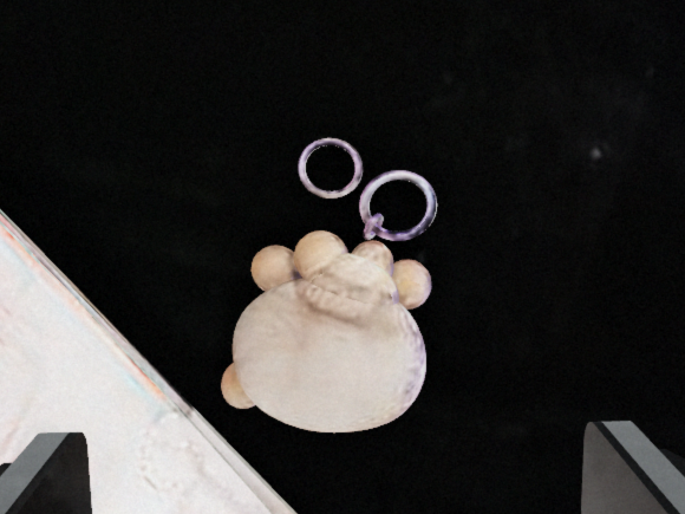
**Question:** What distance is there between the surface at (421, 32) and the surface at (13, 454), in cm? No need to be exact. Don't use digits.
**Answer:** Twenty-two centimetres.

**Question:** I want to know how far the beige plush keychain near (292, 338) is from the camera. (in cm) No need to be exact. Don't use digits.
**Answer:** Twenty-eight centimetres.

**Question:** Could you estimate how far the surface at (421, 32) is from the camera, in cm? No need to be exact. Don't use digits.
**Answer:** Thirty centimetres.

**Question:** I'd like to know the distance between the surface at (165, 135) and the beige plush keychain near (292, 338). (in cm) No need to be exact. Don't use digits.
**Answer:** Nine centimetres.

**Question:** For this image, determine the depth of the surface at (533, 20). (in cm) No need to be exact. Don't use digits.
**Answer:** Thirty centimetres.

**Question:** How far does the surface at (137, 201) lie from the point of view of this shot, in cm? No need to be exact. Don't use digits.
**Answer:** Thirty-one centimetres.

